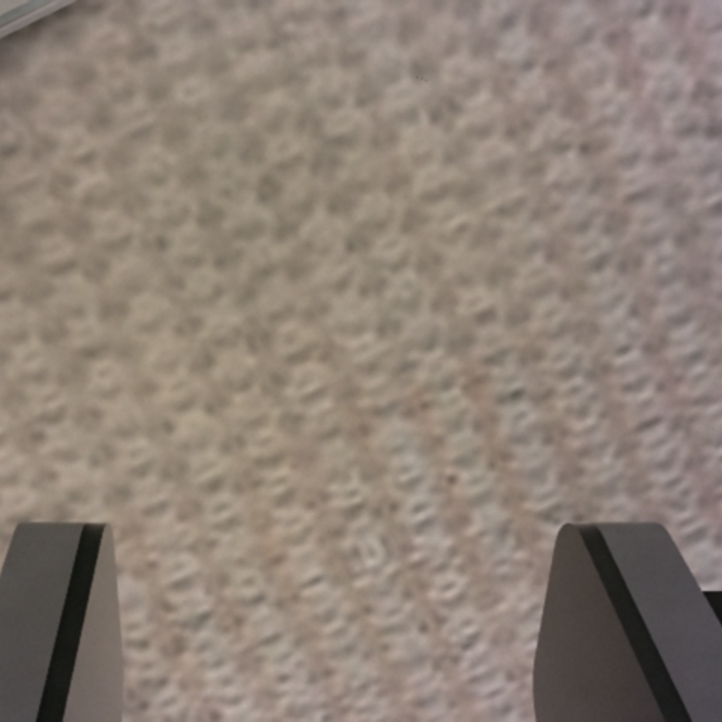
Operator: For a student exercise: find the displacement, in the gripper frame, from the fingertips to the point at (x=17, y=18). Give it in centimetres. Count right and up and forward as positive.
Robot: [-4.7, 2.1, 13.0]
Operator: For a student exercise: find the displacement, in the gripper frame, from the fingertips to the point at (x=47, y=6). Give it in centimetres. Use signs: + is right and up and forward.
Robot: [-4.1, 2.3, 13.1]
